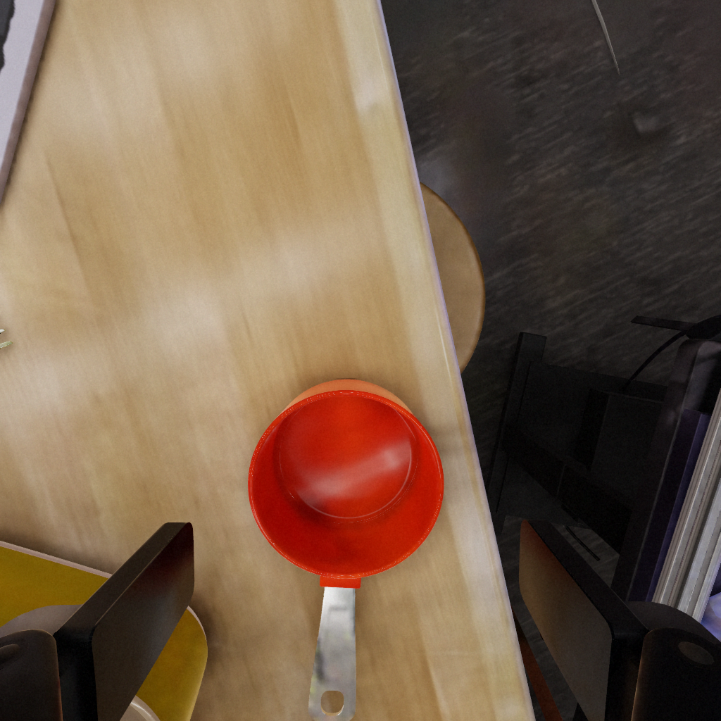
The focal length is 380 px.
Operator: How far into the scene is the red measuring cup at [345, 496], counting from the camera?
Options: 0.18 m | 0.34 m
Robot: 0.18 m
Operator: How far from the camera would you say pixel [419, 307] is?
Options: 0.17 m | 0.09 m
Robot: 0.17 m
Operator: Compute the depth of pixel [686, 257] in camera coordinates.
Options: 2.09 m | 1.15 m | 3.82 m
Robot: 1.15 m
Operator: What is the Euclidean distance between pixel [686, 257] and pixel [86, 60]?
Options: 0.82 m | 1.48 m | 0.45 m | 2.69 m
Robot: 1.48 m
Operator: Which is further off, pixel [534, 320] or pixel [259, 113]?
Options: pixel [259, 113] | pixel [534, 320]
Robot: pixel [534, 320]
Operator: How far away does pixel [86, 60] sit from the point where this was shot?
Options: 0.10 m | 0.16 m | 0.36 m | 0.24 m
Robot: 0.16 m
